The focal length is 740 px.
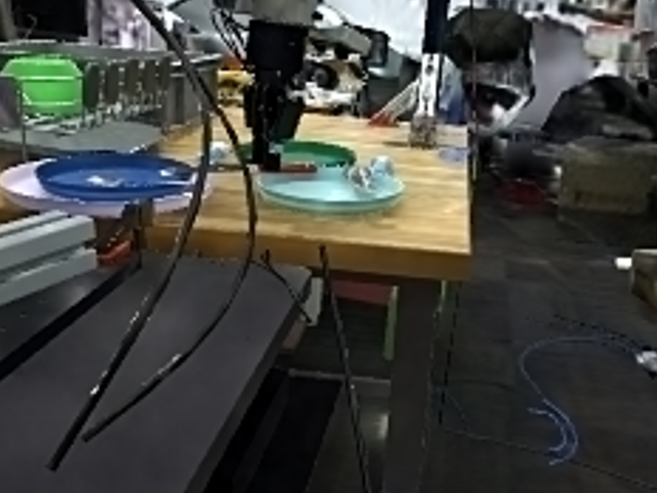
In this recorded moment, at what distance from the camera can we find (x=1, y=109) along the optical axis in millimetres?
991

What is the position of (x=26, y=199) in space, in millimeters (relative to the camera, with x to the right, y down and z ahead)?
(-320, -47, 819)

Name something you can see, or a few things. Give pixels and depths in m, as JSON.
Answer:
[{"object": "light turquoise plate", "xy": [301, 188], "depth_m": 0.987}]

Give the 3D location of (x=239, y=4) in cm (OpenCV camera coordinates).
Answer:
(-10.4, -28.4, 90.6)

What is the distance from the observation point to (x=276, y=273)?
64.6cm

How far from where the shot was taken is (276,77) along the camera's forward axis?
3.021 feet

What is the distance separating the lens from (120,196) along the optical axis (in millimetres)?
866

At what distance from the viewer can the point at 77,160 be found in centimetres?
100.2

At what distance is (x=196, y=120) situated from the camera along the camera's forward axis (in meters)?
1.41

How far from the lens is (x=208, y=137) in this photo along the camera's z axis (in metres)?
0.39

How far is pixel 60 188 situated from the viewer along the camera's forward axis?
86.7 centimetres
